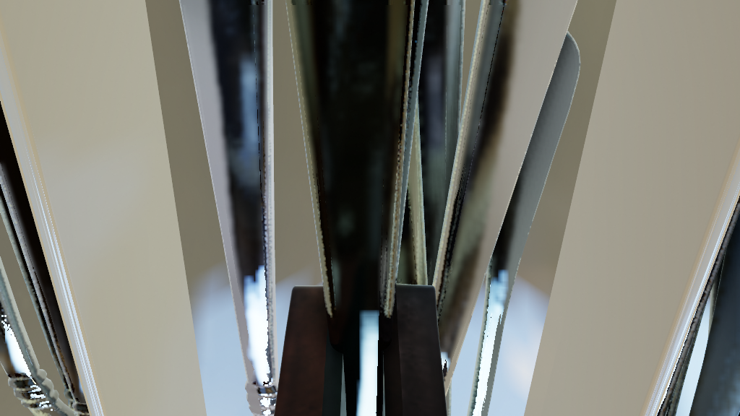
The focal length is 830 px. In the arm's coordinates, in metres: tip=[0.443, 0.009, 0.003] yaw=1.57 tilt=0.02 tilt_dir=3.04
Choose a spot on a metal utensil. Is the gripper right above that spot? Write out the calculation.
Metal utensil: at (492, 128)
Going straight down, the gripper lands at: (363, 202)
Offset right in the image ≈ 0.019 m
Offset up in the image ≈ 0.020 m
Image right, in the arm's axes = (cos(yaw), sin(yaw)) = (cos(1.57), sin(1.57)) = (0.001, 1.000)
Image up, in the arm's axes = (-sin(yaw), cos(yaw)) = (-1.000, 0.001)
Move = offset right × image right + offset up × image up = 0.019 × (0.001, 1.000) + 0.020 × (-1.000, 0.001) = (-0.020, 0.019) m
Goal = tip + move = (0.443, 0.009) + (-0.020, 0.019) = (0.423, 0.028) m
Distance to move = √((-0.020)² + 0.019²) = 0.028 m
Lined up (within 0.02 m)? 0.028 ≥ 0.02, so no
